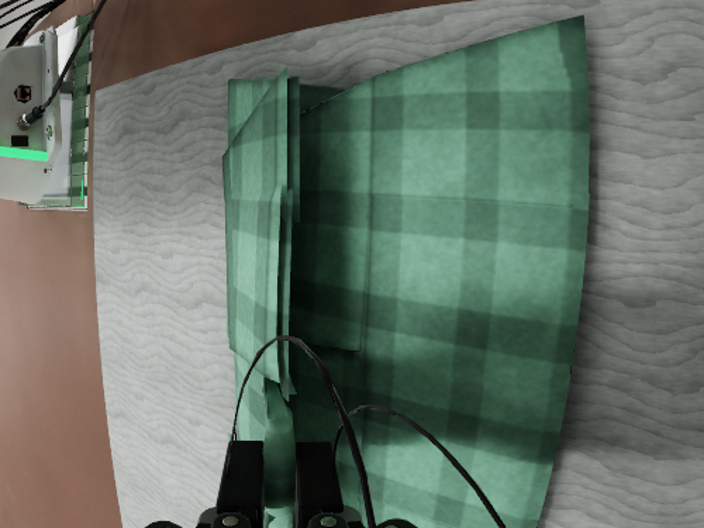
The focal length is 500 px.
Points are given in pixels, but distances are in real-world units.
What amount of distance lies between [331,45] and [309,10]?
0.126 m

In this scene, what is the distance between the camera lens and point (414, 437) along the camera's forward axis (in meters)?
0.201

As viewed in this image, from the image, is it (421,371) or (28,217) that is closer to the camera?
(421,371)

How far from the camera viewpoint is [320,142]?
0.696ft

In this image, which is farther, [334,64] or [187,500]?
[187,500]

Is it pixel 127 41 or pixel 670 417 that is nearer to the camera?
pixel 670 417

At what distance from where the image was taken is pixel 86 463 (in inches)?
22.49

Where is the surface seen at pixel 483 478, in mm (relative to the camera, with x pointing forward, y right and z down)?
(185, 55, 85)

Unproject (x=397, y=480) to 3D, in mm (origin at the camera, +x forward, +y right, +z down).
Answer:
(207, 22, 95)

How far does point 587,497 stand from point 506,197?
4.78 inches

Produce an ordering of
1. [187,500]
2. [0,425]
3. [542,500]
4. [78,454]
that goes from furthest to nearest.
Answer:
[0,425] → [78,454] → [187,500] → [542,500]

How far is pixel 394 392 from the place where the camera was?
20.4 centimetres

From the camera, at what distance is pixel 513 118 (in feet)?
0.550

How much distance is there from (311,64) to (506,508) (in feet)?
0.695

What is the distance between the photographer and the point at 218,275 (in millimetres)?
268

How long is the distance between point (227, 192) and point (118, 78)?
316 millimetres

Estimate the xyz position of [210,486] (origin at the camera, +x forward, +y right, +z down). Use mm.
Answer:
(294, -89, 146)

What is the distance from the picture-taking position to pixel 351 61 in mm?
209

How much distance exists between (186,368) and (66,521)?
0.631 meters

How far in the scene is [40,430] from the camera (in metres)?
0.660

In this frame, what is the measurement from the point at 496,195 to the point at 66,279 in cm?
54.4

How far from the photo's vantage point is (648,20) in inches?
5.61

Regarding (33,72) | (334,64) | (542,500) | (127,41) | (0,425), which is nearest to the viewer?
(542,500)
